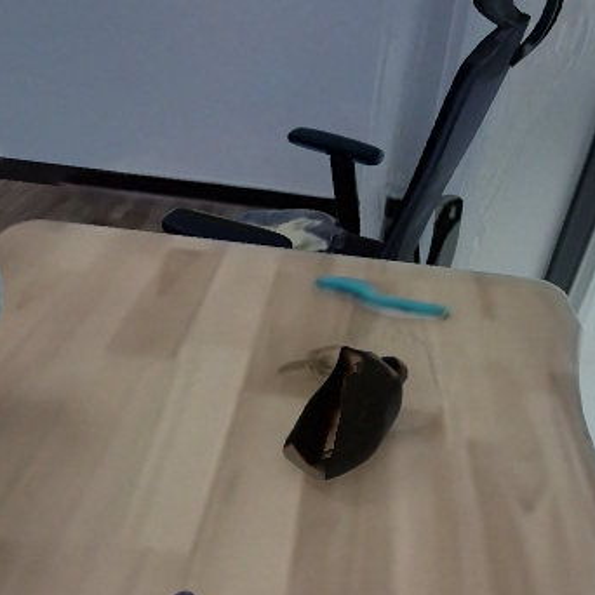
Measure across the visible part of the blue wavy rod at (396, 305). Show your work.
Actual size ≈ 17.4 cm
Opposite edges: (318, 279), (441, 320)
Size in pixels = sqrt((441 - 318)^2 + (320 - 279)^2) = 130 px
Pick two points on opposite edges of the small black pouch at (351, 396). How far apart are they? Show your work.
Actual size ≈ 11.8 cm
Opposite edges: (324, 479), (367, 351)
Size in pixels = sqrt((367 - 324)^2 + (479 - 351)^2) = 135 px
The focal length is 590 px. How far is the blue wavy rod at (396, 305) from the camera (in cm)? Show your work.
Distance from the camera = focal length * actual size / size in pixels = 590 * 17.4 / 130 = 79.0 cm
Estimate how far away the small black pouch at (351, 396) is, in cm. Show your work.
Distance from the camera = focal length * actual size / size in pixels = 590 * 11.8 / 135 = 51.6 cm
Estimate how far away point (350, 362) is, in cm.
50.7
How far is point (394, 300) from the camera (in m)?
0.778
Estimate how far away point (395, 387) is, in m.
0.556
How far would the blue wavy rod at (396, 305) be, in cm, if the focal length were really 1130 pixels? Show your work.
Distance from the camera = focal length * actual size / size in pixels = 1130 * 17.4 / 130 = 151.2 cm
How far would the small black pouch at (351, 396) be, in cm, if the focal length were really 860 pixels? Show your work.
Distance from the camera = focal length * actual size / size in pixels = 860 * 11.8 / 135 = 75.2 cm
